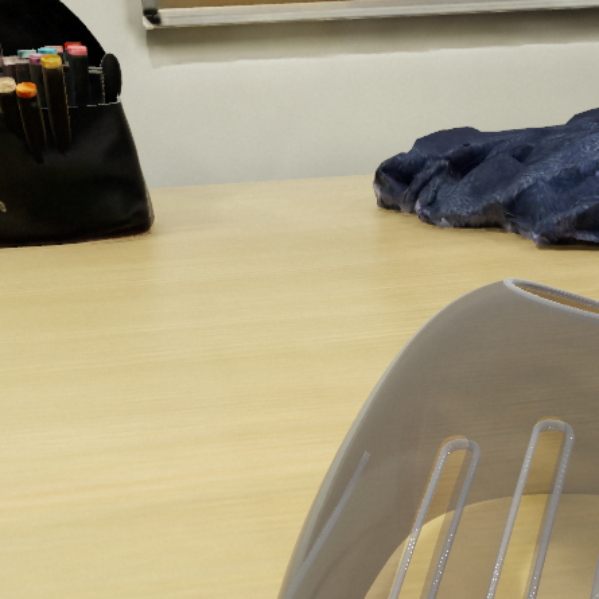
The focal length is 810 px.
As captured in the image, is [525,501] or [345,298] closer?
[525,501]

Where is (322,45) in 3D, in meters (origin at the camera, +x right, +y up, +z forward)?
(0.026, 0.292, 0.922)

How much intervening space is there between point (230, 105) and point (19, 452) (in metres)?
0.683

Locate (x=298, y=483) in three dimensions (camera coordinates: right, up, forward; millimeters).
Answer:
(-1, -63, 279)

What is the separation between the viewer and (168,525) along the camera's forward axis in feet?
0.839

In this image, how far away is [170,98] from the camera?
0.912m

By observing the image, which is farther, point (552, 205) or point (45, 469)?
point (552, 205)

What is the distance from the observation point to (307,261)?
562mm

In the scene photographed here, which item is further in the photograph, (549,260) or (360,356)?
(549,260)

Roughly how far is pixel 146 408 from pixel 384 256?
0.272m

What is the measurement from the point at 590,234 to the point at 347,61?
0.458 metres

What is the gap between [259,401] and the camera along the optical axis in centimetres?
34.3

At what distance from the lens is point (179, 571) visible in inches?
9.19

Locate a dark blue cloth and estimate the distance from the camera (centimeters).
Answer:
(514, 187), 60.5 centimeters

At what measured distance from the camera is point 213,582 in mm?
229

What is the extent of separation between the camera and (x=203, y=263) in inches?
22.39

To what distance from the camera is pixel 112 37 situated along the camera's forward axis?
0.883 m

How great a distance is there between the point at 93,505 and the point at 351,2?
75.3 centimetres
